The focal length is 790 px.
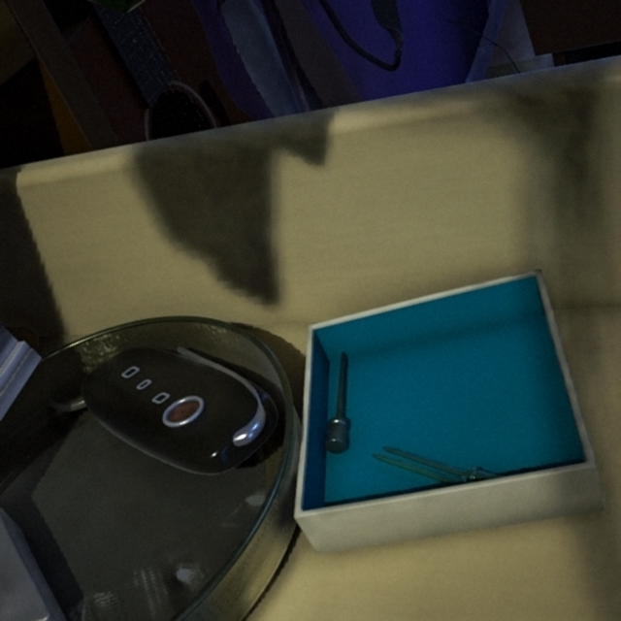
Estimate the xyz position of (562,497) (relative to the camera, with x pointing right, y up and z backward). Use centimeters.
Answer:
(5.7, -4.2, -17.9)

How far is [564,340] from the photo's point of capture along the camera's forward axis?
0.226 m

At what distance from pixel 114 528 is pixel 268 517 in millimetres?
63

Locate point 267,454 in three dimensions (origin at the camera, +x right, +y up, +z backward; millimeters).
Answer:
(-12, -42, -229)

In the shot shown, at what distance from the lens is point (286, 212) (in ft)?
0.794

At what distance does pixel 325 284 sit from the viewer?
25.8cm

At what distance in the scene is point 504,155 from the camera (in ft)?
0.677

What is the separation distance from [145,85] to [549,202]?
1.851 ft

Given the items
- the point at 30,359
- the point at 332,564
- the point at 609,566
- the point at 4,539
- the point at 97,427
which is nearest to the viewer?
the point at 609,566

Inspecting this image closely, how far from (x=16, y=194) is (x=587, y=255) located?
187 millimetres

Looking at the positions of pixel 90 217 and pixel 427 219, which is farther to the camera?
pixel 90 217

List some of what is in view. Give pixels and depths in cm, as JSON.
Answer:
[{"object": "key fob", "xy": [138, 399], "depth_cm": 23.6}, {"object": "small metal pin", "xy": [336, 436], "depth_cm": 21.8}]

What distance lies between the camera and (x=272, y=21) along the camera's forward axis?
1.063m

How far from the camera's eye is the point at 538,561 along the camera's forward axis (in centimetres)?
17.7

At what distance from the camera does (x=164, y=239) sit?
26.6 centimetres

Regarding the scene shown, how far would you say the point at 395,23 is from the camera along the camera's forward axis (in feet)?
4.843

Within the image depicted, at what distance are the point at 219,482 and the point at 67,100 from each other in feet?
0.481

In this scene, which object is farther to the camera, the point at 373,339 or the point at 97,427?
the point at 97,427
